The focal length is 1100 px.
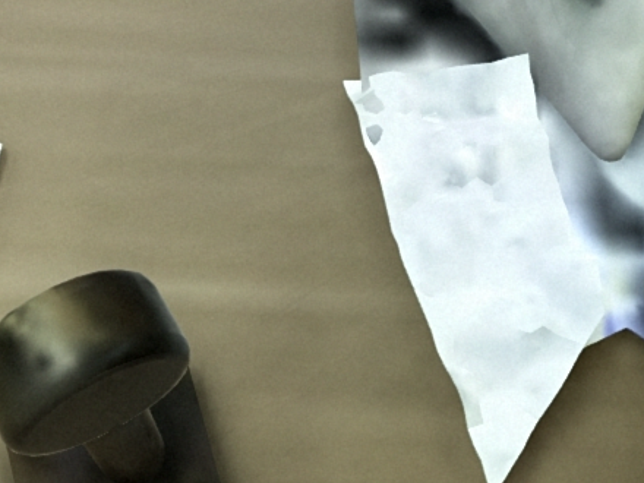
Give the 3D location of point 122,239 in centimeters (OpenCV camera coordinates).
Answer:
(-5.0, -0.1, 27.6)

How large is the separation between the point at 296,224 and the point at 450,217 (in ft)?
0.126

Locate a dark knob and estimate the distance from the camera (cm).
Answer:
(133, 404), 20.0 cm

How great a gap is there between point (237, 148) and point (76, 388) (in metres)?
0.125

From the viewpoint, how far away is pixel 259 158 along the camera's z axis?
290 mm

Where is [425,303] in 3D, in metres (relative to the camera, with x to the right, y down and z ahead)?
(0.025, 0.015, 0.270)

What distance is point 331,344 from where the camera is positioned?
0.272m

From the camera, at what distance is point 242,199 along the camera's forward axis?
285mm

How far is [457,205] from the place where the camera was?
27.8 cm

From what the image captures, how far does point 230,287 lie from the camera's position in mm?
275

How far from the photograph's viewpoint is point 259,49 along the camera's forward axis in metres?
0.304

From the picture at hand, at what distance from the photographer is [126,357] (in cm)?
17.9

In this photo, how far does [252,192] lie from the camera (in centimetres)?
28.6
